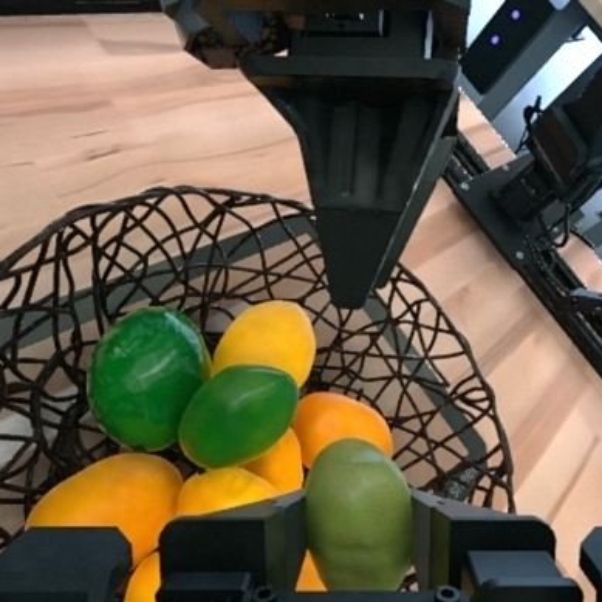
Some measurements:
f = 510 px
How much farther forward along the gripper's pointing direction is the green fruit seen at <163, 375> than the fingertips?
[A] 75 millimetres
[B] 129 millimetres
[C] 44 millimetres
[D] 223 millimetres
[A] 75 millimetres

Q: how far are the fingertips from the dark green fruit seen at <248, 409>?
[A] 80 millimetres
[B] 144 millimetres
[A] 80 millimetres

Say the move that gets the fingers lined up with the green fruit seen at <163, 375>.
[A] 106 millimetres right, 30 millimetres down
[B] 106 millimetres left, 30 millimetres up
[C] 106 millimetres left, 30 millimetres down
[D] 106 millimetres right, 30 millimetres up
[B] 106 millimetres left, 30 millimetres up

